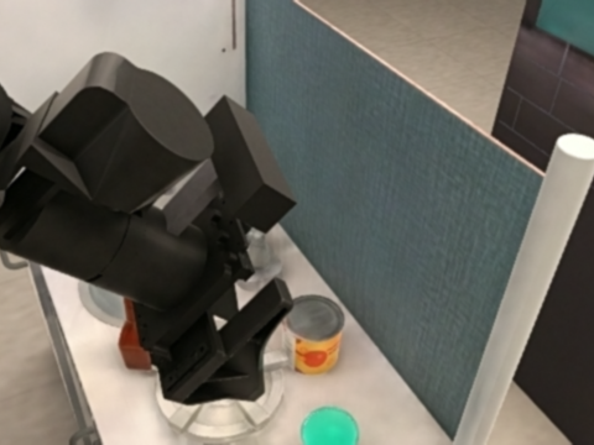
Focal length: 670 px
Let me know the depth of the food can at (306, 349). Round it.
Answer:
66 cm
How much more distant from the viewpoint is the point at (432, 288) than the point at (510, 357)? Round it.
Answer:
14 cm
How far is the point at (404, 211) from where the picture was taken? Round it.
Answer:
60 cm
